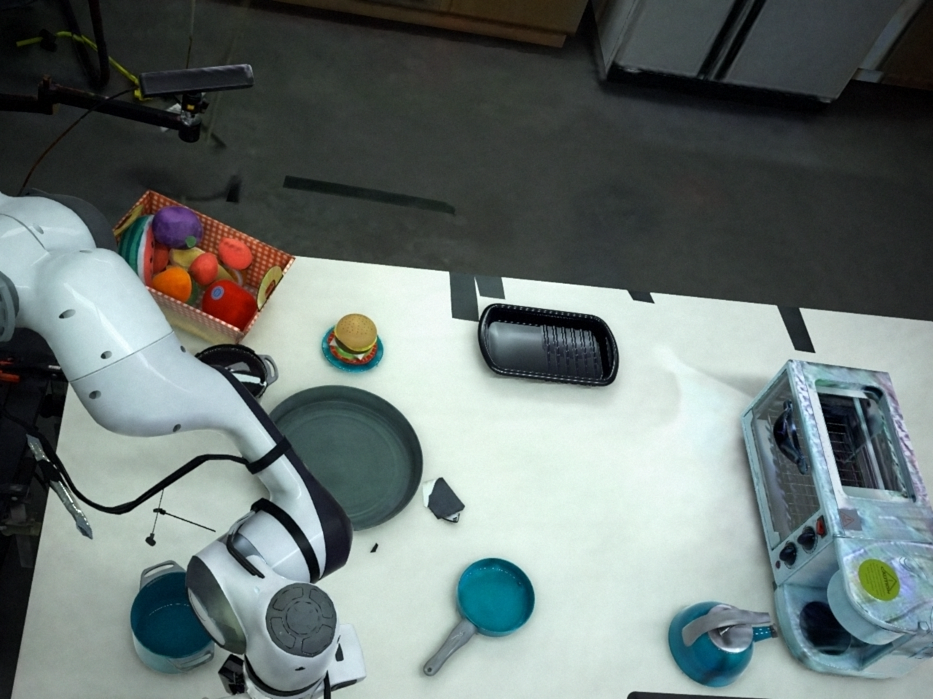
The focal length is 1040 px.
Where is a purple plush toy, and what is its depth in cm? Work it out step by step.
Position in the image: (188, 231)
Edge pixels: (151, 227), (202, 227)
Size in the image = 202 - 151 = 51 px
Actual size ≈ 7.7 cm
Distance from the camera = focal length * actual size / size in the image = 1040 * 7.7 / 51 = 157.0 cm
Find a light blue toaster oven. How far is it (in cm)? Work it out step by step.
Position in the image: (821, 475)
Edge pixels: (817, 362), (875, 678)
Size in the image = sqrt((875 - 817)^2 + (678 - 362)^2) = 321 px
Actual size ≈ 48.3 cm
Distance from the camera = focal length * actual size / size in the image = 1040 * 48.3 / 321 = 156.5 cm
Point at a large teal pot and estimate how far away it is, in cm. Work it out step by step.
Position in the image: (169, 636)
Edge pixels: (144, 569), (185, 672)
Size in the image = sqrt((185 - 144)^2 + (672 - 569)^2) = 111 px
Actual size ≈ 14.4 cm
Distance from the camera = focal length * actual size / size in the image = 1040 * 14.4 / 111 = 134.9 cm
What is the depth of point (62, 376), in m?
1.564
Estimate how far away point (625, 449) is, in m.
1.728
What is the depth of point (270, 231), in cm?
280.8
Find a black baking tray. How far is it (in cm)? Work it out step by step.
Position in the image: (531, 337)
Edge pixels: (477, 336), (618, 354)
Size in the image = sqrt((618 - 477)^2 + (354 - 336)^2) = 142 px
Actual size ≈ 25.2 cm
Distance from the camera = focal length * actual size / size in the image = 1040 * 25.2 / 142 = 184.6 cm
